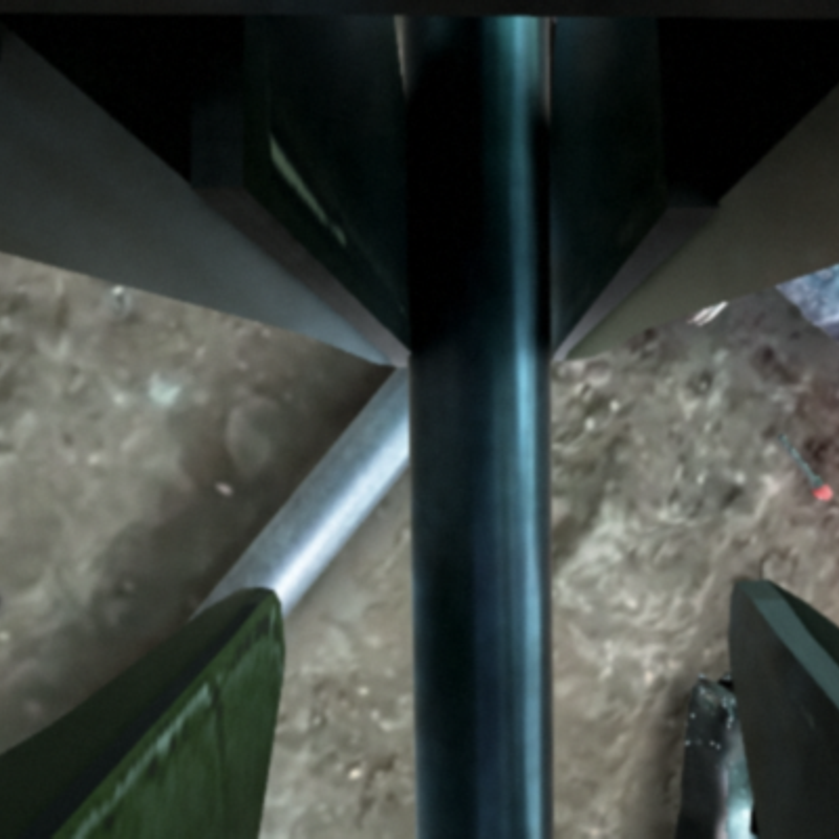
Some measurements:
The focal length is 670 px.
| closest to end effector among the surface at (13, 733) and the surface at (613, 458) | The surface at (613, 458). |
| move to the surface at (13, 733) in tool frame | Left 0.150 meters, down 0.082 meters and forward 0.103 meters. |
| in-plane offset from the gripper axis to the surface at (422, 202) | Left 0.011 meters and up 0.058 meters. |
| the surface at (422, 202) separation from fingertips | 0.060 meters. |
